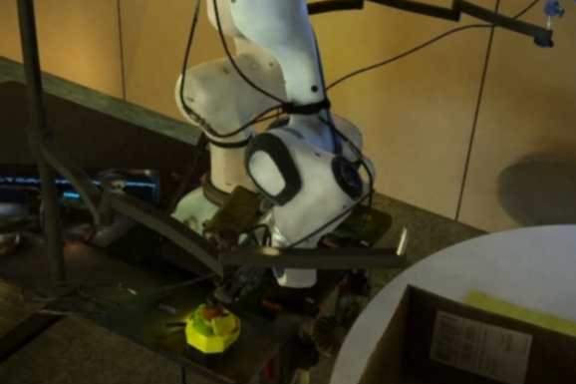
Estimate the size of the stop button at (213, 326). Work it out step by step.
True size ≈ 9.6 cm
Edge pixels: (191, 357), (226, 310)
Size in the image = √((226 - 191)² + (357 - 310)²) = 59 px
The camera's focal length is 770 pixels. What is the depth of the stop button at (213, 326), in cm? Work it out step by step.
Depth = focal length × true size / size in the image = 770 × 9.6 / 59 = 125.3 cm
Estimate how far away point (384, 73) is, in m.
3.06
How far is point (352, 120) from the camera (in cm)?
322.1
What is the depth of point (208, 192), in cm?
144.2
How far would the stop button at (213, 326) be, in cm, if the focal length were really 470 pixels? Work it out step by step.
Depth = focal length × true size / size in the image = 470 × 9.6 / 59 = 76.5 cm
